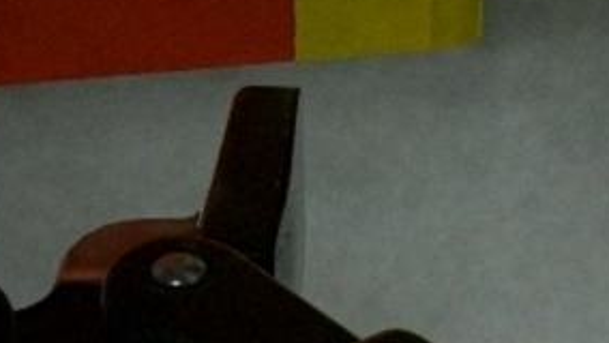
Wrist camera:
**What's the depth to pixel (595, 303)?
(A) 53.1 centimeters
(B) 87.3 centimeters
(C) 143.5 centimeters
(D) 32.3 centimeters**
D

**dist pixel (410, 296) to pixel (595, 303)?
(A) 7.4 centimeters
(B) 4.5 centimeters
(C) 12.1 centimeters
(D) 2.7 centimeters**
B

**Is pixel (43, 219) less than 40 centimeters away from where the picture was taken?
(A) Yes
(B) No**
A

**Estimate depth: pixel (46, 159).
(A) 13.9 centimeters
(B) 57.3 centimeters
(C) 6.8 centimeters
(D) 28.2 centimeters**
D

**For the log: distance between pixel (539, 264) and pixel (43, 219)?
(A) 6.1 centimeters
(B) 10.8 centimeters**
B

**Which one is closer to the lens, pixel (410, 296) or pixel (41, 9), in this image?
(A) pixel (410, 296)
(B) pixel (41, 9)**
B

